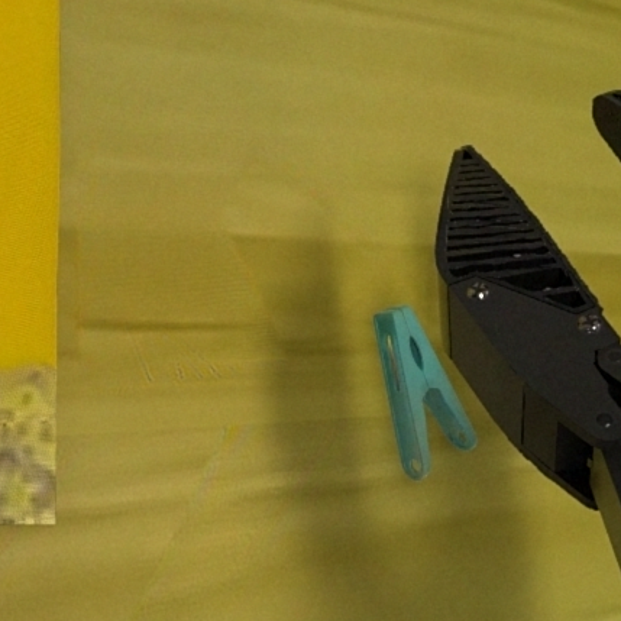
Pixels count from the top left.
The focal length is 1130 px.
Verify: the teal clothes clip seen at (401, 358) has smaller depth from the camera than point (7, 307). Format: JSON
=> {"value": false}
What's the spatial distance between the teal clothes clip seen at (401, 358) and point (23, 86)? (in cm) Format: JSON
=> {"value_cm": 14.6}
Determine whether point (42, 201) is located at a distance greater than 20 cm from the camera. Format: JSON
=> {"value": true}
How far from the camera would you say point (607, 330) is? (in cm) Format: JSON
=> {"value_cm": 22.9}
